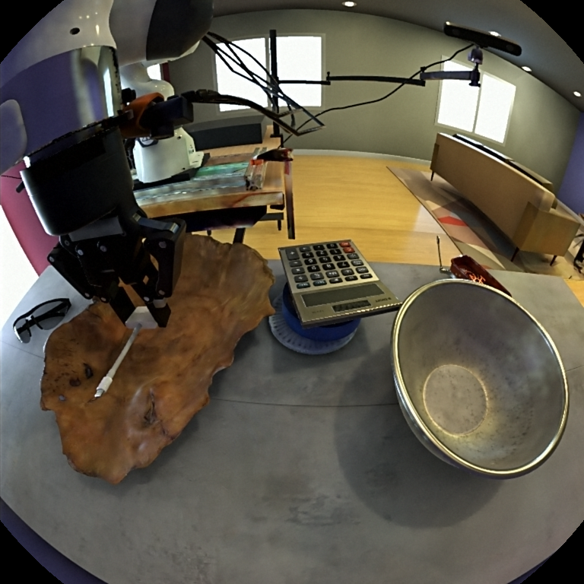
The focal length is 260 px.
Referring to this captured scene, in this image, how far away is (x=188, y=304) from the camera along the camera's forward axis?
11.82 inches

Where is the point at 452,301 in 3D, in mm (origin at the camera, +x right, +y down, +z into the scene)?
(173, 10, 237)

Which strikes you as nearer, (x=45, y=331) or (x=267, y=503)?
(x=267, y=503)

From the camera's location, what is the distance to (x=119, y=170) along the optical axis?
12.0 centimetres

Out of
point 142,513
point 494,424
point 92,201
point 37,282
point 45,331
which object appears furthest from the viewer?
point 37,282

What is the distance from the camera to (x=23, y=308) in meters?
0.308

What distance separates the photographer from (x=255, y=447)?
7.52 inches

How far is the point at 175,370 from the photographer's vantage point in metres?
0.229

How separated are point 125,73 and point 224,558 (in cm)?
75.3

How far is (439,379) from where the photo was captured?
22.6cm

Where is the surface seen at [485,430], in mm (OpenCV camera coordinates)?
(191, 137, 175)

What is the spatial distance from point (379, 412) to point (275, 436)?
0.098 metres

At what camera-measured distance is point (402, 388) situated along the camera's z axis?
150 mm

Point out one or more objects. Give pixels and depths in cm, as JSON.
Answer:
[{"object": "silver metal bowl", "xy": [475, 401], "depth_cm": 20.2}, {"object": "black sunglasses", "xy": [49, 310], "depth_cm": 27.0}, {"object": "silver calculator", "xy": [330, 286], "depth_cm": 26.4}, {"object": "white adapter", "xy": [138, 322], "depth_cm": 20.8}]

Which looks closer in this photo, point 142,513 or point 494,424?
point 142,513

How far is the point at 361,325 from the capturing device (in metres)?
0.287

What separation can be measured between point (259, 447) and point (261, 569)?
112 mm

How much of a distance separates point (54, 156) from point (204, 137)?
1.000 meters
